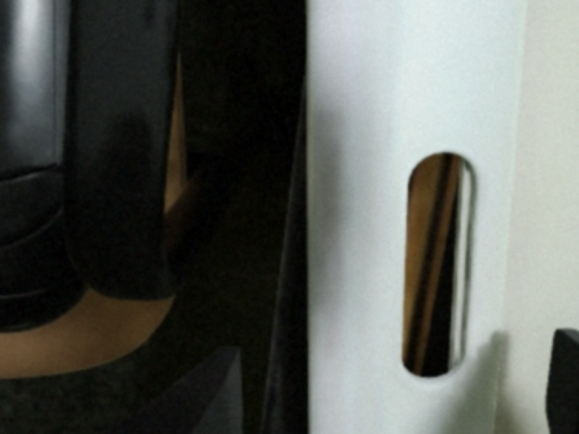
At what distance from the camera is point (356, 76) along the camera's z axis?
13.0 cm

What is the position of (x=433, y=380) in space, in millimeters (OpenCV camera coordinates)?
(24, 28, 153)

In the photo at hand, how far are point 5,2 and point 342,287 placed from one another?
185 mm

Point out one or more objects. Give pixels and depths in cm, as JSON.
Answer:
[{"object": "white screen bezel", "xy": [444, 19], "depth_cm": 13.0}]

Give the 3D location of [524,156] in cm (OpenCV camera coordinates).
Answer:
(3.7, -1.0, 14.2)

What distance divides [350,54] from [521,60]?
2.6 cm

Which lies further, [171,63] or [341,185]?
[171,63]

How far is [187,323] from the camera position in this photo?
976 mm

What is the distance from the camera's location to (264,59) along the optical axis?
88.8 centimetres

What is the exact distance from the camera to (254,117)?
0.670 m

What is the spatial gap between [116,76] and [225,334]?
754 mm

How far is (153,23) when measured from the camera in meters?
0.236

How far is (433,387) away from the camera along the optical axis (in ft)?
0.499

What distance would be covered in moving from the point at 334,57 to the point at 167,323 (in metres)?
0.870

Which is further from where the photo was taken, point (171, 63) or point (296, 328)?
point (171, 63)

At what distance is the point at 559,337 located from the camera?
12.4 cm

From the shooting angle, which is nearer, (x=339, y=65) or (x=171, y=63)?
(x=339, y=65)

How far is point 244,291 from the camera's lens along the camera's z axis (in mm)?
962
